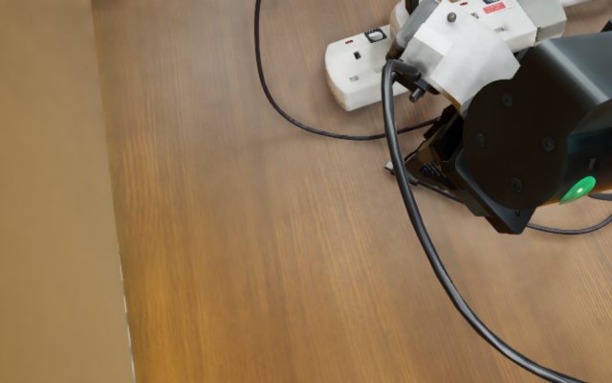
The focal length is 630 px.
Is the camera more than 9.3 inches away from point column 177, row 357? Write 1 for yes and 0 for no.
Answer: 1
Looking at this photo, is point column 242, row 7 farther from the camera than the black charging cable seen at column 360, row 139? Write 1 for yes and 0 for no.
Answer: 1
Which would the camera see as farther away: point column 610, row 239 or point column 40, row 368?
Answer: point column 610, row 239
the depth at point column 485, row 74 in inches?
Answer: 14.2
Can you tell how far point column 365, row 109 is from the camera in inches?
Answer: 21.4
